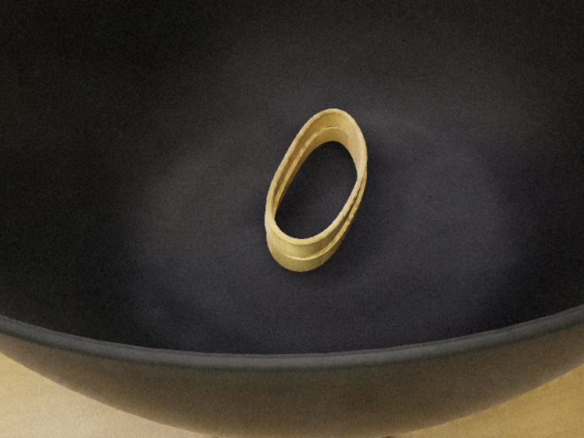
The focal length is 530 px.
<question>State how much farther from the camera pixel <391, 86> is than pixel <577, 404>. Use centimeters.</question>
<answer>6.9</answer>
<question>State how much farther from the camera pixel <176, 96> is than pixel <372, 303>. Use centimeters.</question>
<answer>5.2</answer>
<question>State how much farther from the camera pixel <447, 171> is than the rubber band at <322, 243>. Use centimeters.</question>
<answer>2.5</answer>
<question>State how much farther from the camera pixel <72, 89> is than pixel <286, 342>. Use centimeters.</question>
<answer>3.8</answer>
